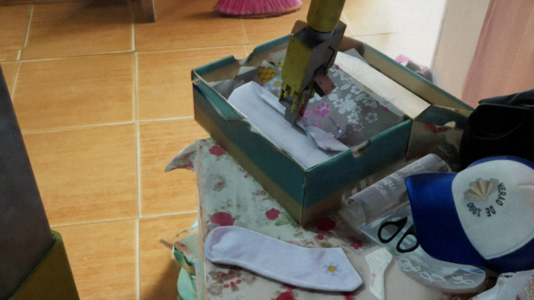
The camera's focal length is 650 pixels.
What is the true length of the white daisy sock at <270, 257>, not its size in pixels? Approximately 252 millimeters.
If I'm looking through this camera, how far away is the translucent strip at <377, 283>? Approximately 1006 millimeters.
Who is nearer to the camera, the pink broom at <245, 3> or the white daisy sock at <270, 257>? The white daisy sock.
